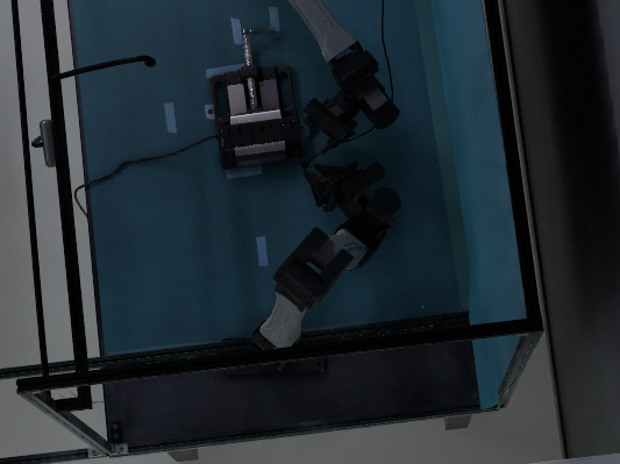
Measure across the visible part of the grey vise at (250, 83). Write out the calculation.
Physical span ~ 19.2 cm
Edges: (243, 30), (256, 121)
Span in the image = sqrt((256 - 243)**2 + (121 - 30)**2) = 92 px
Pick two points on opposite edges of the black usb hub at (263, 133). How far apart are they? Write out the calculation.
Physical span ~ 16.9 cm
Edges: (218, 139), (303, 128)
Span in the image = sqrt((303 - 218)**2 + (139 - 128)**2) = 86 px
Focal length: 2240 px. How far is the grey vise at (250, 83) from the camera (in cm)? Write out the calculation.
Distance from the camera = focal length * physical span / span in the image = 2240 * 19.2 / 92 = 467.5 cm
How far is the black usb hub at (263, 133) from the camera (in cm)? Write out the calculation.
Distance from the camera = focal length * physical span / span in the image = 2240 * 16.9 / 86 = 440.2 cm
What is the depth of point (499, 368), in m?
4.16
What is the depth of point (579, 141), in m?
4.02
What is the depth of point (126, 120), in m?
4.49
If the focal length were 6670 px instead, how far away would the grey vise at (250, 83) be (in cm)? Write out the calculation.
Distance from the camera = focal length * physical span / span in the image = 6670 * 19.2 / 92 = 1392.0 cm
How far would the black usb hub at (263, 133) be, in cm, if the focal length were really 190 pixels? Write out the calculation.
Distance from the camera = focal length * physical span / span in the image = 190 * 16.9 / 86 = 37.3 cm
